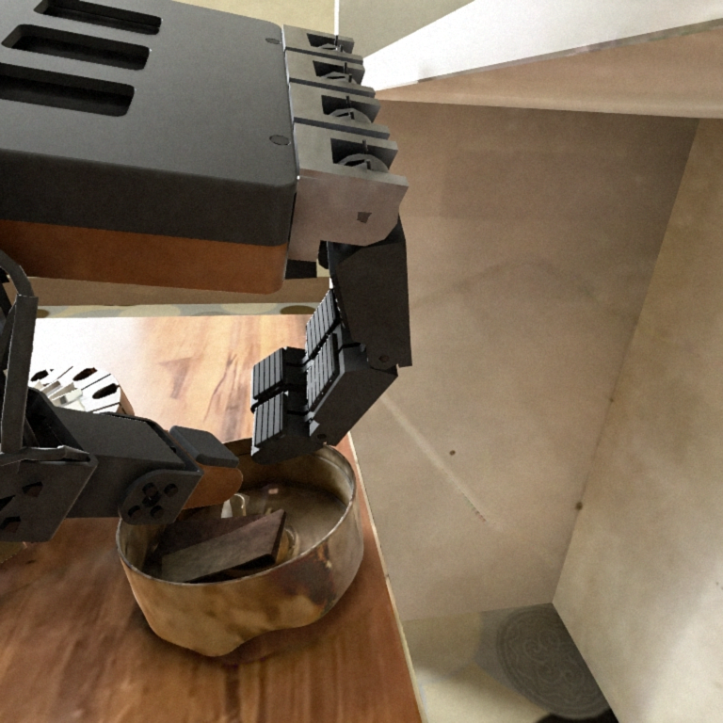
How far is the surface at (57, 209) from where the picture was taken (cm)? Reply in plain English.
11.3 centimeters.

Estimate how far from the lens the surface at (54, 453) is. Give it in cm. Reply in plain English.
That's 11.6 centimeters.

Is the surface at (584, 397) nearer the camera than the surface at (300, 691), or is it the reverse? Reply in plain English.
That would be the surface at (300, 691).

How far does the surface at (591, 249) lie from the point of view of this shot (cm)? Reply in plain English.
50.9 centimeters or so.

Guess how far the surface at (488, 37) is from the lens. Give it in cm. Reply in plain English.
The camera is 13.1 centimeters from the surface at (488, 37).

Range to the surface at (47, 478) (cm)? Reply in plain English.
It's 12.1 centimeters away.

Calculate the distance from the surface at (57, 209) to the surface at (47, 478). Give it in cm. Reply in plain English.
About 6.3 centimeters.

